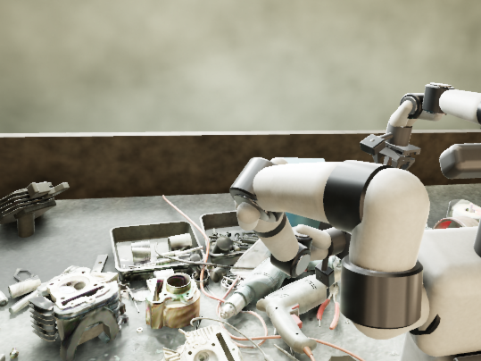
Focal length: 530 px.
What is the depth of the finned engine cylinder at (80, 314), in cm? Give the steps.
True size ≈ 14.4 cm
Edges: (62, 276), (92, 337)
Apparent size = √((92 − 62)² + (337 − 276)²) = 68 px
Depth = focal length × true size ÷ apparent size = 530 × 14.4 ÷ 68 = 112.2 cm
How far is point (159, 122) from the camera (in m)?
2.791
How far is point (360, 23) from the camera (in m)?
2.842
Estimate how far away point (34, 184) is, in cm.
139.7
